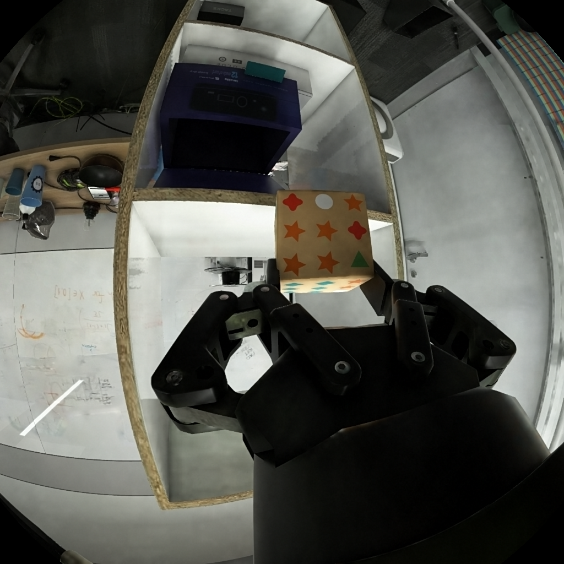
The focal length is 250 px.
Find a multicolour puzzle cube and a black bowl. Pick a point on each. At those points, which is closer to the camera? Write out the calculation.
Multicolour puzzle cube: at (339, 238), depth ≈ 14.0 cm
Black bowl: at (99, 168), depth ≈ 62.9 cm
Depths: 14.0 < 62.9
Answer: multicolour puzzle cube
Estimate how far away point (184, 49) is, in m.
0.238
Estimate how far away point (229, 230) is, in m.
0.294
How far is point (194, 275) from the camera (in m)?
1.224
